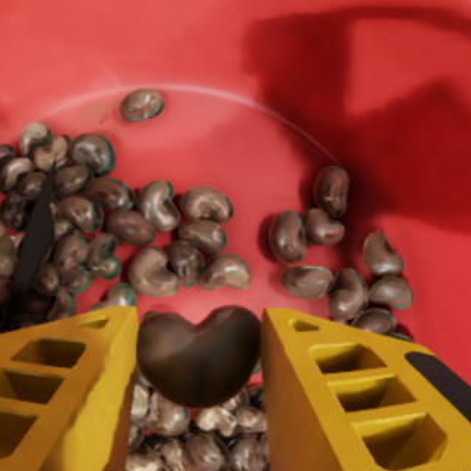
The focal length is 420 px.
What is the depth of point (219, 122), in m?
0.288
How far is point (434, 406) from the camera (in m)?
0.044
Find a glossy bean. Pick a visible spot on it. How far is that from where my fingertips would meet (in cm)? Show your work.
Where the fingertips would meet: at (197, 324), depth ≈ 9.1 cm
Glossy bean: at (289, 234), depth ≈ 24.2 cm
Ahead = object depth - fingertip depth = 24.2 - 9.1 = 15.1 cm
Right of the fingertips ≈ 5.4 cm
Down from the fingertips ≈ 0.0 cm
Total distance = sqrt(ahead^2 + right^2 + down^2) = sqrt(15.1^2 + 5.4^2 + 0.0^2) = 16.0 cm
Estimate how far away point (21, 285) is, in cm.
23.0
